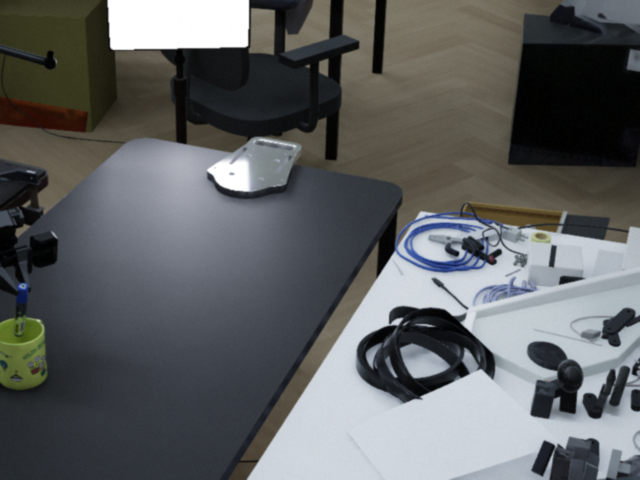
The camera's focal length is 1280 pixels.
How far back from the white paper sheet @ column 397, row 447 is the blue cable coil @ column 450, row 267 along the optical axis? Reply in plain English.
Estimated 0.5 metres.
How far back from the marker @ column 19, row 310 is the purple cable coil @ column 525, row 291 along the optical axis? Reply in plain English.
Estimated 0.4 metres.
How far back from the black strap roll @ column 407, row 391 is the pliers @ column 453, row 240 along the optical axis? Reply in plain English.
Estimated 0.5 metres.
